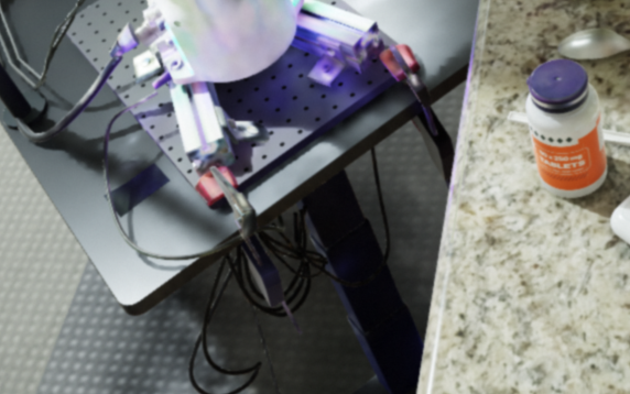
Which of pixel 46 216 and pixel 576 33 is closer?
pixel 576 33

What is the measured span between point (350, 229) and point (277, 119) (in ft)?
0.769

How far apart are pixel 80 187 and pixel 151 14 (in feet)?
0.746

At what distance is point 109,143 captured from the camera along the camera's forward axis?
1306mm

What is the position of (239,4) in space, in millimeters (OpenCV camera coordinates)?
(-83, -211, 1145)

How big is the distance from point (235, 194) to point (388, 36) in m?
0.293

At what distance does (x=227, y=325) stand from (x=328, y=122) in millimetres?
890

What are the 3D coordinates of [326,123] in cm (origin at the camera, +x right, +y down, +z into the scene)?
(1.3, -8.4, 120.4)

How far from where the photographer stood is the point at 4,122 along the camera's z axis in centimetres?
137.8

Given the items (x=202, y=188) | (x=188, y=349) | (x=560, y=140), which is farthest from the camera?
(x=188, y=349)

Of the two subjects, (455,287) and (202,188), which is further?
(202,188)

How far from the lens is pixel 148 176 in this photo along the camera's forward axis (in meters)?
1.250

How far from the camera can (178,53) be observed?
1.246 metres

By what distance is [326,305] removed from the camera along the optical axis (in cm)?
197.2

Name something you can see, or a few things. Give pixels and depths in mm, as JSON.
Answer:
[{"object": "silver metal spoon", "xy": [607, 47], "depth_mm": 847}, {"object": "bottle", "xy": [576, 137], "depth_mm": 725}]

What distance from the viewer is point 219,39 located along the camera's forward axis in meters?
1.166

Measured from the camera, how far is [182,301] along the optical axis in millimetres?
2077

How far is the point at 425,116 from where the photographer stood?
4.002ft
